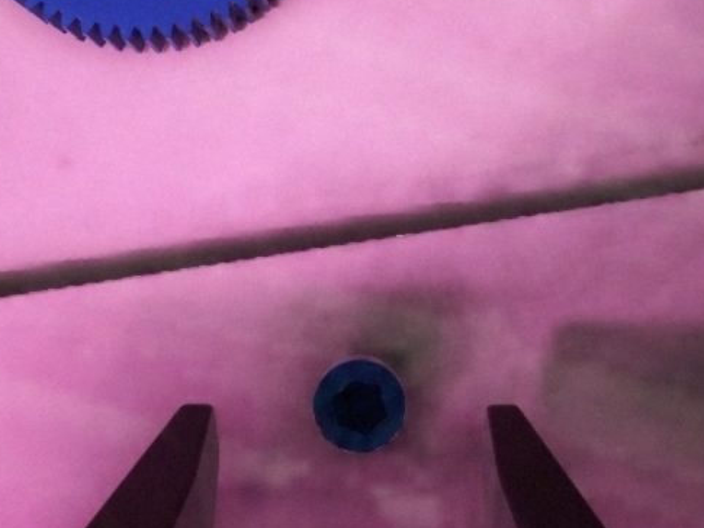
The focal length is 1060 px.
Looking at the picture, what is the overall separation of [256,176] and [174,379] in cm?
3.6

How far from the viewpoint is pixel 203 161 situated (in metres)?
0.17

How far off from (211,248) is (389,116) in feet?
0.12

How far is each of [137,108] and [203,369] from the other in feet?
0.15

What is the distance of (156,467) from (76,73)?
77 mm

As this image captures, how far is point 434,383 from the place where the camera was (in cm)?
16.0

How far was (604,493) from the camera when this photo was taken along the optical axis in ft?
0.52

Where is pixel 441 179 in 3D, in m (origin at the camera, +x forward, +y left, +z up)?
(0.173, -0.015, 0.014)

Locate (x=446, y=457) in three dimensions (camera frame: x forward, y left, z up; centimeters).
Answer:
(16.0, -1.4, -2.9)

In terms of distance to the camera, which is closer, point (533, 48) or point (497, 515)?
point (497, 515)

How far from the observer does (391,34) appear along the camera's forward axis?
0.17 m

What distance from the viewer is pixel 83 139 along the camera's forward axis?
0.572 feet

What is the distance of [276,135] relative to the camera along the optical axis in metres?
0.17

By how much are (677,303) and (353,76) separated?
0.06m

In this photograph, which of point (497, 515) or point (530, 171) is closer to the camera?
point (497, 515)

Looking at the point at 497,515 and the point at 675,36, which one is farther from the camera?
the point at 675,36

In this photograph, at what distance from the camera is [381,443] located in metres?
0.14

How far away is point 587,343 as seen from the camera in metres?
0.16

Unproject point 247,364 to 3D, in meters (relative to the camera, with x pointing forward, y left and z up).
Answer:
(0.160, 0.016, -0.015)

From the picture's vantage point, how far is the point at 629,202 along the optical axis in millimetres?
160
